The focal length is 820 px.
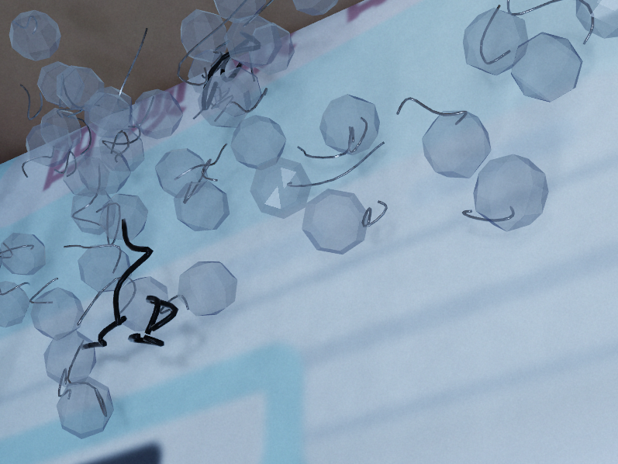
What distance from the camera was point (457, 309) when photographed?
5.49 inches

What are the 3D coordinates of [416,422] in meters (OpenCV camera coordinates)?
(0.018, 0.031, 0.132)

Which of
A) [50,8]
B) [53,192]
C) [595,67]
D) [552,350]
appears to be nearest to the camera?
[552,350]

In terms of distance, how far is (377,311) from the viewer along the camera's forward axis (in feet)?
0.492

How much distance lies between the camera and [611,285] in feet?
0.409

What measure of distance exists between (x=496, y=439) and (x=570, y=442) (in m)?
0.011

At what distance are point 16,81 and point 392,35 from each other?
125 mm

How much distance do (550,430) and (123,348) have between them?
0.107 metres

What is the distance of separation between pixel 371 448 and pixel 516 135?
0.064 m

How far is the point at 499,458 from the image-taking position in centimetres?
12.0

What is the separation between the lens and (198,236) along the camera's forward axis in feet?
0.645

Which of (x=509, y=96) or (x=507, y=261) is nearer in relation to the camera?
(x=507, y=261)

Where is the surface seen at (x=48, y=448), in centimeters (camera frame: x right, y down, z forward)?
(-6.0, 5.0, 18.8)

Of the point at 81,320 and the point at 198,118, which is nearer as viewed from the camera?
the point at 81,320

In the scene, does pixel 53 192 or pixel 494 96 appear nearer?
pixel 494 96

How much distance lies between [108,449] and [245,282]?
0.152 ft

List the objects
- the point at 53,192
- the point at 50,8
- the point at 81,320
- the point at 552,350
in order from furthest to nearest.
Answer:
the point at 53,192 → the point at 50,8 → the point at 81,320 → the point at 552,350

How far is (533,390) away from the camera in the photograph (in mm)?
123

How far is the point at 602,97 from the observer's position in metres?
0.145

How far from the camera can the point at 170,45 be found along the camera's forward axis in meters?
0.230

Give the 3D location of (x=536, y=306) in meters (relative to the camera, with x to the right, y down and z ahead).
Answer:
(0.036, 0.012, 0.130)

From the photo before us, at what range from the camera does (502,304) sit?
0.441 feet
